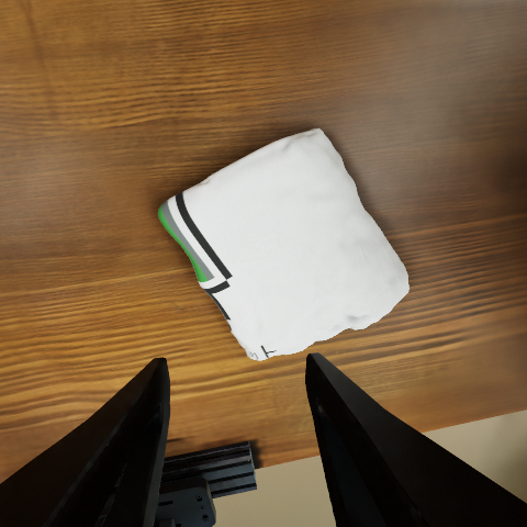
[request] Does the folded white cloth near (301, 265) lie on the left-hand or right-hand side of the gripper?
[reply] Right.
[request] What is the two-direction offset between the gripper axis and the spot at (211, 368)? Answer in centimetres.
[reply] 3.4 centimetres to the left and 16.3 centimetres down.
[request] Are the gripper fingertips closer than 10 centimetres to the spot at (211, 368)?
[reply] Nope.
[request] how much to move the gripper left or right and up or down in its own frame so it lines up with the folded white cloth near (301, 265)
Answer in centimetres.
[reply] 4.8 centimetres to the right and 3.4 centimetres down.
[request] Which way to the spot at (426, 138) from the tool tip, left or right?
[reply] Right.
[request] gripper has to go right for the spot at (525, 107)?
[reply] Yep.
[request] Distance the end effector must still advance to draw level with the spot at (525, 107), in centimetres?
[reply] About 20.3 centimetres.
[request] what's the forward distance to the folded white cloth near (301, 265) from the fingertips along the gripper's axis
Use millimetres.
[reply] About 143 millimetres.
